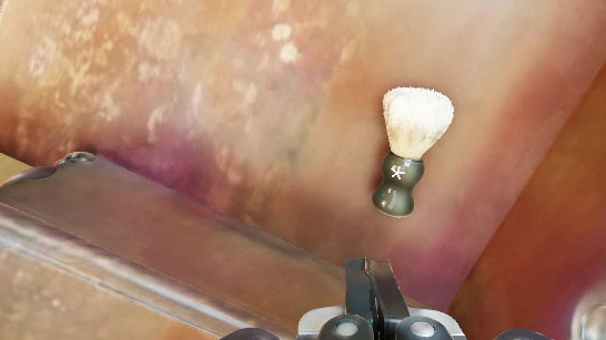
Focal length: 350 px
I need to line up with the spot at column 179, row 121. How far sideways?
14.5cm to the left
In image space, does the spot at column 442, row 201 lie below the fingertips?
no
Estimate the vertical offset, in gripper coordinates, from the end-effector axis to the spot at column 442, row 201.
1.5cm down
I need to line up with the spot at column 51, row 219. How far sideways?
18.6cm to the left
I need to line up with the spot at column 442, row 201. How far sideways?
8.1cm to the right
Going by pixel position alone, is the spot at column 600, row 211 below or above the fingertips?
above
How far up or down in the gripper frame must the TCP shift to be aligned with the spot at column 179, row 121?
5.6cm up
